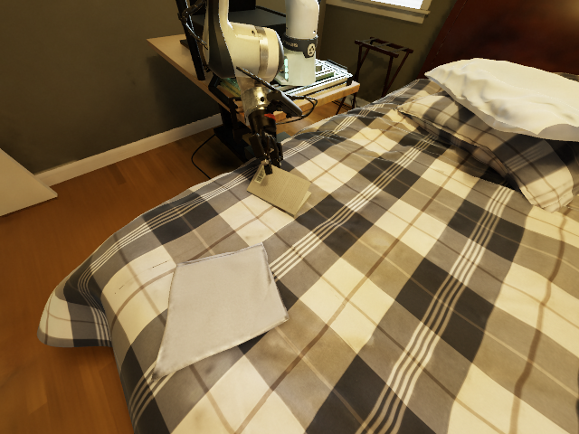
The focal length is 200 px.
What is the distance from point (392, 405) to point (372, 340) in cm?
9.5

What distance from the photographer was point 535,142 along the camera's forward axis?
657 mm

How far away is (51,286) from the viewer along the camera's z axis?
104.9cm

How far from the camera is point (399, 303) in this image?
454mm

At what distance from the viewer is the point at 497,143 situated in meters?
0.707

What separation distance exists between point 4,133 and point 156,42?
1028mm

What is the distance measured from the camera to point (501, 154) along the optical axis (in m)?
0.701

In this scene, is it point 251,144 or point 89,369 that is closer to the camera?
point 251,144

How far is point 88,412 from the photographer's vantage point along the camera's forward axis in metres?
0.782

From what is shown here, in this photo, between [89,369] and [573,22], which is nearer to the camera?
[89,369]

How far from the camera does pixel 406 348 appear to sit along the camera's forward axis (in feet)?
1.321

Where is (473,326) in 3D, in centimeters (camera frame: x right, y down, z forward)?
(39.4, 23.5, 43.4)

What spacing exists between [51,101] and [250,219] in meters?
1.632

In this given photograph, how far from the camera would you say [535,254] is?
0.531m

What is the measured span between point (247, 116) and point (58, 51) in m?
1.423

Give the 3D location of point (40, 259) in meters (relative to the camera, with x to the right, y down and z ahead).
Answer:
(-1.387, 0.239, 1.129)

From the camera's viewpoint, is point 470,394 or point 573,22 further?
point 573,22

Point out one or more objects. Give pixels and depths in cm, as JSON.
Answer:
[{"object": "grey folded cloth", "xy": [247, 290], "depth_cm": 43.0}, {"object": "luggage rack", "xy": [378, 49], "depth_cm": 157.0}, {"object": "book", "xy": [293, 192], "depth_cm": 58.2}, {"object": "white pillow", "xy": [526, 107], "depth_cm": 55.8}]
